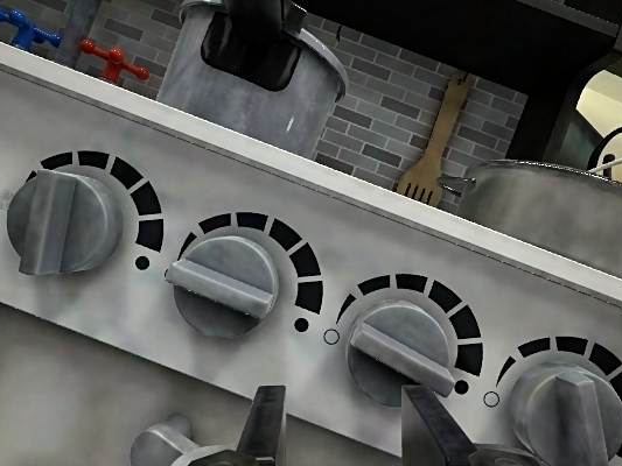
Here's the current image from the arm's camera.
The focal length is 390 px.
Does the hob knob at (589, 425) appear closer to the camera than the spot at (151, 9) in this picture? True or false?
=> True
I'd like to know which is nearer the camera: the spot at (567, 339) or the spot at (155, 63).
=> Of the spot at (567, 339) and the spot at (155, 63), the lower depth value goes to the spot at (567, 339).
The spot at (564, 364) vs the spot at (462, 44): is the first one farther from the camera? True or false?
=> False
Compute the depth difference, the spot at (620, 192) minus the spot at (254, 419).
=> With the spot at (254, 419) set to zero depth, the spot at (620, 192) sits at 4.9 in.
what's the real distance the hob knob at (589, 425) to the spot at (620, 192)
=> Measured point to point, the hob knob at (589, 425) and the spot at (620, 192) are 5.2 in apart.
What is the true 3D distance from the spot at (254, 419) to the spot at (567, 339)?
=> The actual distance between the spot at (254, 419) and the spot at (567, 339) is close to 5.6 in.
